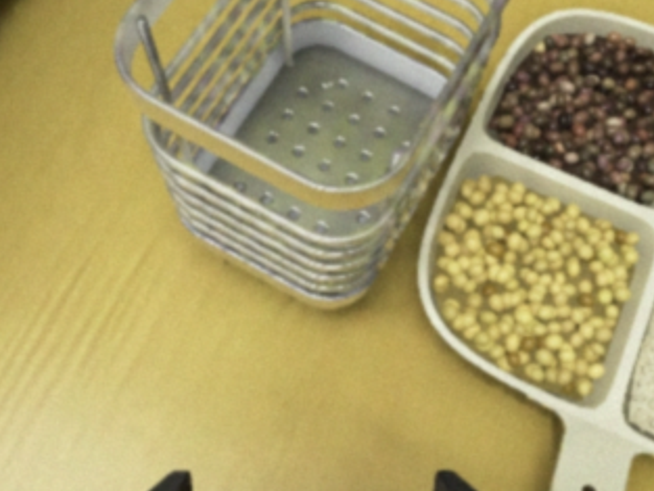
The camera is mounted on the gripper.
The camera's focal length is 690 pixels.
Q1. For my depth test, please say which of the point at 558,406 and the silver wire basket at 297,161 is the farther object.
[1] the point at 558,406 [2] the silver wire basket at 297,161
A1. [2]

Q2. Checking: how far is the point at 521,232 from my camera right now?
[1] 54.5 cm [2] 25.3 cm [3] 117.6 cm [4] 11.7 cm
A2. [2]

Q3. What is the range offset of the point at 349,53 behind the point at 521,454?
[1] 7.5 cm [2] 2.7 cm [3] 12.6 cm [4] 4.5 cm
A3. [4]

